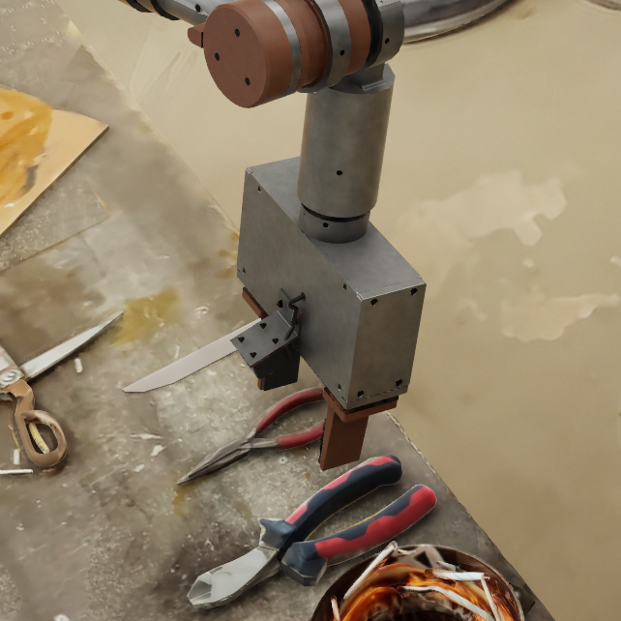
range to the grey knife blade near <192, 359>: 1.38 metres
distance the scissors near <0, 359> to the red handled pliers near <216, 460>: 0.21 metres
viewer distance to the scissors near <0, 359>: 1.41 metres
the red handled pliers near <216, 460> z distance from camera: 1.30 metres
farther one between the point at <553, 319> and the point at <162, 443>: the point at <553, 319>
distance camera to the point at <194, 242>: 1.48 metres
